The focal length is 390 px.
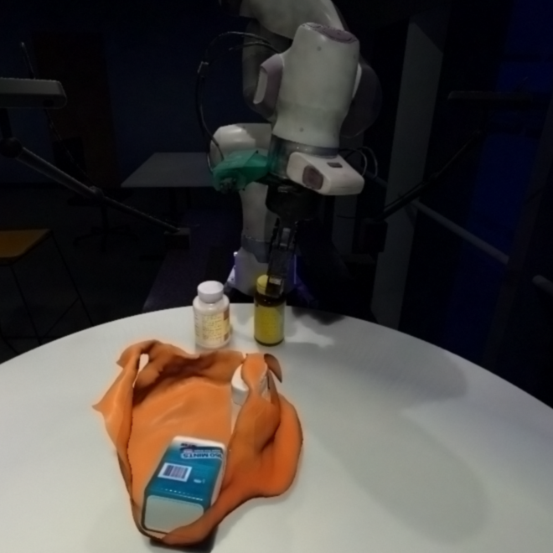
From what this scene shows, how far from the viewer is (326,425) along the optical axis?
0.50 metres

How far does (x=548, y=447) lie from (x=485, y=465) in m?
0.09

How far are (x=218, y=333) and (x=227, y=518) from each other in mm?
251

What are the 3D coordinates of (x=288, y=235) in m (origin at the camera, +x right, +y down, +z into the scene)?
(0.014, -0.058, 0.503)

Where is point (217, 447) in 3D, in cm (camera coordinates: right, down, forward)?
(-6.2, 17.0, 41.6)

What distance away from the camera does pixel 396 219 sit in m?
2.17

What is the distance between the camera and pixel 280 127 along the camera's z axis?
0.46 meters

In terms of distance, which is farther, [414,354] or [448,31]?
[448,31]

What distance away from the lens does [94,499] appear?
1.325 ft

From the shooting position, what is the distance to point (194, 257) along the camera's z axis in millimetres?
1193

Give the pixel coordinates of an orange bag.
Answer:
(169, 408)

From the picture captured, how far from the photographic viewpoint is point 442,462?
0.47 metres

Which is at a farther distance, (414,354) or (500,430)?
(414,354)

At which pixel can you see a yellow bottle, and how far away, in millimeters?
[266,322], 598 millimeters

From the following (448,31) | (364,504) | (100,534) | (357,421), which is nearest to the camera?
(100,534)

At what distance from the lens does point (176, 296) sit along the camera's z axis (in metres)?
0.98

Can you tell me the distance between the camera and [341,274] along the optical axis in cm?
114.0

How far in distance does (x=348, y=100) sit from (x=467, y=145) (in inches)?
28.03

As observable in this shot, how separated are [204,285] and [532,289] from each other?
1105 mm

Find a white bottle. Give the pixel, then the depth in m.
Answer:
(210, 327), 0.588 m
